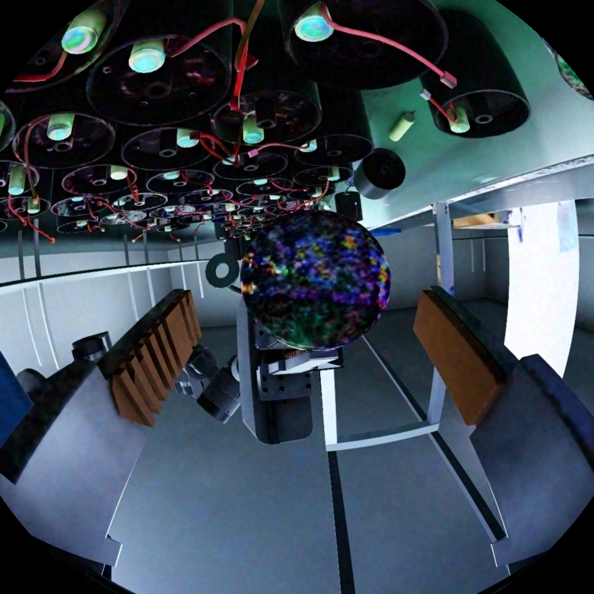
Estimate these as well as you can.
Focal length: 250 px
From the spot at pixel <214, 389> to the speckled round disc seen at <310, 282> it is 29.9 centimeters.
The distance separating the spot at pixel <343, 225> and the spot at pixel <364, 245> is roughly 1.5 centimeters.
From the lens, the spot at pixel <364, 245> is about 11.8 centimeters away.
